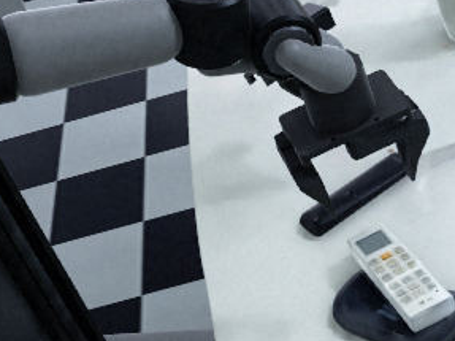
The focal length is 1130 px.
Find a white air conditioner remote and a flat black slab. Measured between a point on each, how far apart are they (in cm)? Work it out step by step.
White air conditioner remote: at (424, 295), depth ~ 105.4 cm
Flat black slab: at (390, 330), depth ~ 105.9 cm
Difference in the image plane ~ 4.5 cm
Depth difference = 105.9 - 105.4 = 0.5 cm
Total distance = sqrt(difference in the image plane**2 + depth difference**2) = sqrt(4.5**2 + 0.5**2) = 4.5 cm
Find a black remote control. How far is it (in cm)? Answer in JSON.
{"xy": [384, 175], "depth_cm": 123.3}
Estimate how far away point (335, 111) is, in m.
0.921
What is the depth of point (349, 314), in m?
1.087
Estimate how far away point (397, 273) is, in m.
1.083
